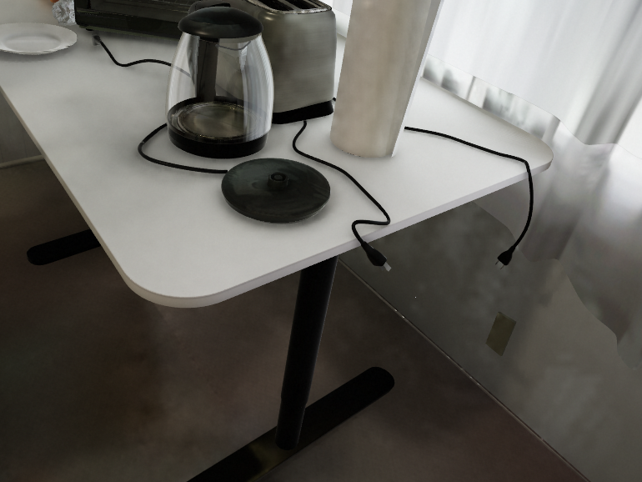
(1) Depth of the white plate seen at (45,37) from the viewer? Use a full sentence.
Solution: From where the picture was taken, the white plate seen at (45,37) is about 1078 millimeters away.
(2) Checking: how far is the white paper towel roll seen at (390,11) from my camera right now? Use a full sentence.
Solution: From the look of it, the white paper towel roll seen at (390,11) is 731 millimeters from the camera.
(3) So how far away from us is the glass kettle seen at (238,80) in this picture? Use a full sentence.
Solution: From the look of it, the glass kettle seen at (238,80) is 742 millimeters from the camera.
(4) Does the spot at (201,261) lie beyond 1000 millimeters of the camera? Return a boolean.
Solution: False
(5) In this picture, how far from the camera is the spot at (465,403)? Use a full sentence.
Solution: The spot at (465,403) lies at roughly 1455 millimeters from the camera.
